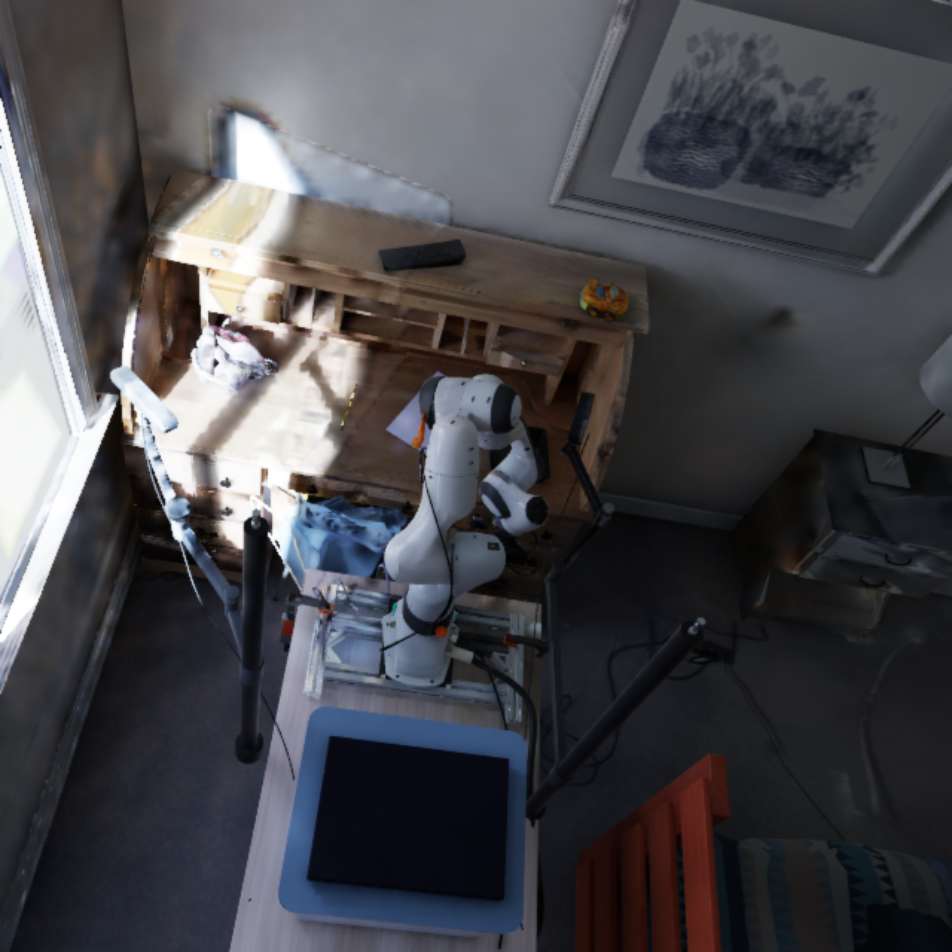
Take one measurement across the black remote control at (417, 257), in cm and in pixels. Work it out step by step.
Actual size ≈ 22.1 cm
Edges: (381, 262), (465, 251)
Size in the image = √((465 − 381)² + (262 − 251)²) = 85 px
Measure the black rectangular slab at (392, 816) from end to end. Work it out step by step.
Actual size ≈ 35.8 cm
Edges: (318, 808), (507, 829)
Size in the image = √((507 − 318)² + (829 − 808)²) = 190 px
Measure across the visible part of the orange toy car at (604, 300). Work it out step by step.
Actual size ≈ 12.5 cm
Edges: (580, 293), (627, 307)
Size in the image = √((627 − 580)² + (307 − 293)²) = 49 px
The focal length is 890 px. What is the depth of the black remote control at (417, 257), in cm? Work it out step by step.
Distance from the camera = focal length × actual size / size in the image = 890 × 22.1 / 85 = 231.4 cm
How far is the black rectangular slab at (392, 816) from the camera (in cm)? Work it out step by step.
Distance from the camera = focal length × actual size / size in the image = 890 × 35.8 / 190 = 167.7 cm
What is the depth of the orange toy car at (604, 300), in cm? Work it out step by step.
Distance from the camera = focal length × actual size / size in the image = 890 × 12.5 / 49 = 227.0 cm
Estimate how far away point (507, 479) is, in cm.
217.2
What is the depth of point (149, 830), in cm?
248.8
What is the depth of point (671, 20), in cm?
190.9
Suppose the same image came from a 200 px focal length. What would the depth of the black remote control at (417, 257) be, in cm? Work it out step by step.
Distance from the camera = focal length × actual size / size in the image = 200 × 22.1 / 85 = 52.0 cm
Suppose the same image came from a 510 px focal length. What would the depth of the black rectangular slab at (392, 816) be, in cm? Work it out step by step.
Distance from the camera = focal length × actual size / size in the image = 510 × 35.8 / 190 = 96.1 cm
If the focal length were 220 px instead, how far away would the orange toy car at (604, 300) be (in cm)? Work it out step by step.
Distance from the camera = focal length × actual size / size in the image = 220 × 12.5 / 49 = 56.1 cm
